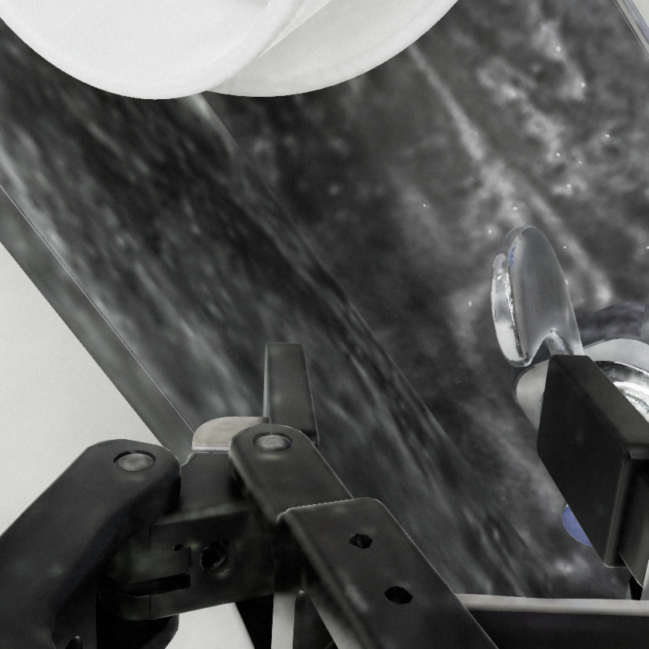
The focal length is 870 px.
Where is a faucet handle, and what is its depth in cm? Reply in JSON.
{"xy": [519, 259], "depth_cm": 17.1}
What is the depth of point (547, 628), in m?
0.091
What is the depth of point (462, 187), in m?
0.273
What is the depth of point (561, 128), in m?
0.252
